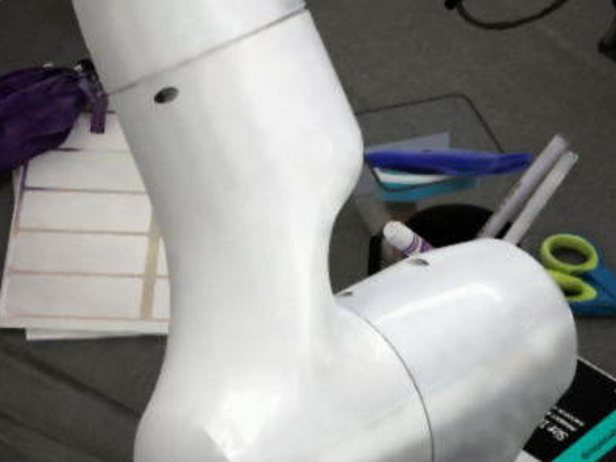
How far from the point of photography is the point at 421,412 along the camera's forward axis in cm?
159.1

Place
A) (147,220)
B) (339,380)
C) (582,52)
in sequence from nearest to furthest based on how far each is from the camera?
(339,380), (147,220), (582,52)

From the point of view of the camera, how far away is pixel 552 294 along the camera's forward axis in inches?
65.01

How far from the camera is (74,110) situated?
246.6 cm

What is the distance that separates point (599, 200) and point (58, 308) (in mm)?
423

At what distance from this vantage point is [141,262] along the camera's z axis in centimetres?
235.1

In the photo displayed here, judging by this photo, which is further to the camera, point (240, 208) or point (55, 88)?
point (55, 88)

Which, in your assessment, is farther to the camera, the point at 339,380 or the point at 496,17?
the point at 496,17

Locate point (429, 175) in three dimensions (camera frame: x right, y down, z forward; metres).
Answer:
(0.088, -0.040, 2.342)

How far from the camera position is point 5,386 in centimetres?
224.7

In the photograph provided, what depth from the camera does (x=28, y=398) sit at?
7.340 feet

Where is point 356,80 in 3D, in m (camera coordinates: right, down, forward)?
(0.038, -0.119, 2.551)

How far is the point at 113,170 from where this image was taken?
244.0 centimetres

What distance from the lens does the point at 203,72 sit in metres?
1.567

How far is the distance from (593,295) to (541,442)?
0.172 meters

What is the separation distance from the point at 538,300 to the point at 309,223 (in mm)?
142

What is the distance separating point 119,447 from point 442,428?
2.074ft
